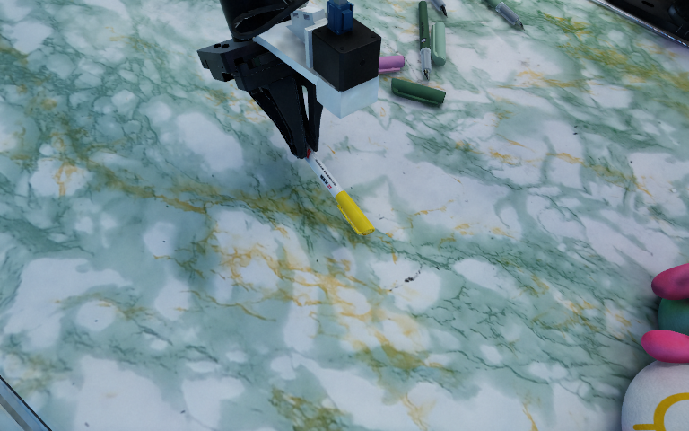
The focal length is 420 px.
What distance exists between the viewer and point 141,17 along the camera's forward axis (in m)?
0.471

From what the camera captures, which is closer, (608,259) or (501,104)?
(608,259)

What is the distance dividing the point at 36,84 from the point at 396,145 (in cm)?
36.5

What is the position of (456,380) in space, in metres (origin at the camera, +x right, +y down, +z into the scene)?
(0.086, 0.127, 0.325)

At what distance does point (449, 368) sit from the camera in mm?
328

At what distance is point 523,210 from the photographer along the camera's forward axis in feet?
1.296

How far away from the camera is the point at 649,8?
52.2cm

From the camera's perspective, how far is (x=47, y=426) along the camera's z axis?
29.3 cm

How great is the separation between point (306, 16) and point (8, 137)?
0.322 meters

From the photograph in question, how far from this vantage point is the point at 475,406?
1.042ft

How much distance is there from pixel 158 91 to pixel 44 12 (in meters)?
0.177

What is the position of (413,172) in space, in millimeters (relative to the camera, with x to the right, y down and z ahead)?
(66, -41, 405)

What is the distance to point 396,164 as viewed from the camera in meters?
0.408

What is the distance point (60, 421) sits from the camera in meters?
0.295

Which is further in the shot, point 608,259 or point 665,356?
point 608,259

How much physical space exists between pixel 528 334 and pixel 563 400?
0.052 metres
